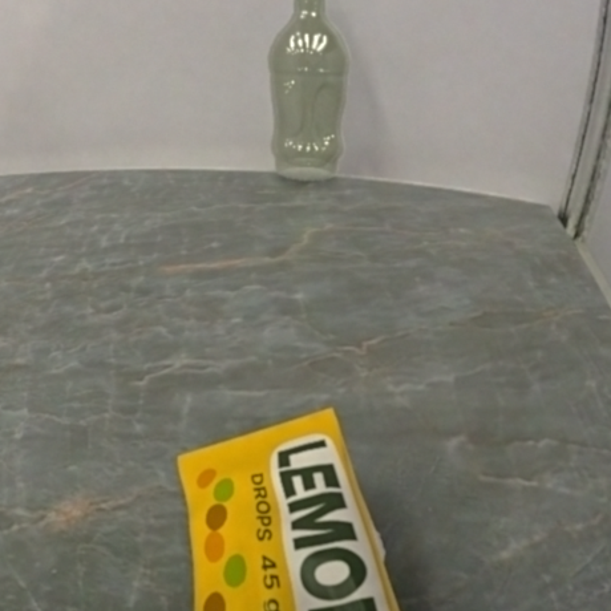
what depth is the surface at (79, 421) at
Answer:
about 19.3 cm
Does the camera see the surface at (561, 573) from a shorter distance than the glass bottle at pixel (314, 68)?
Answer:
yes
Is the surface at (4, 318) nearer the camera than the surface at (534, 214), or is it the reverse?
Answer:
the surface at (4, 318)
